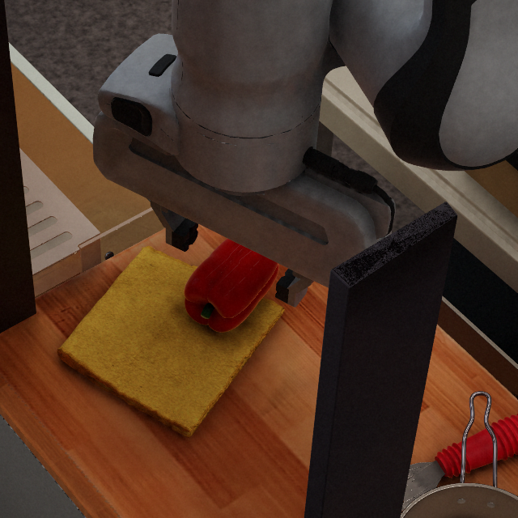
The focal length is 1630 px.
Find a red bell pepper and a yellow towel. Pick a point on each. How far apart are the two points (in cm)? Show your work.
Red bell pepper: at (205, 303), depth ≈ 106.6 cm
Yellow towel: at (182, 364), depth ≈ 105.8 cm
Difference in the image plane ≈ 4.3 cm
Depth difference = 106.6 - 105.8 = 0.8 cm
Distance = sqrt(difference in the image plane^2 + depth difference^2) = sqrt(4.3^2 + 0.8^2) = 4.4 cm
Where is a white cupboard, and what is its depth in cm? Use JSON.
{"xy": [25, 64], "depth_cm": 136.8}
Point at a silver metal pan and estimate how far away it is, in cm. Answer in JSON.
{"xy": [427, 504], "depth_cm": 97.9}
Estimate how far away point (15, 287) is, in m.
1.062
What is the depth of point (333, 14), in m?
0.898
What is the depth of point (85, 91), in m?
1.944
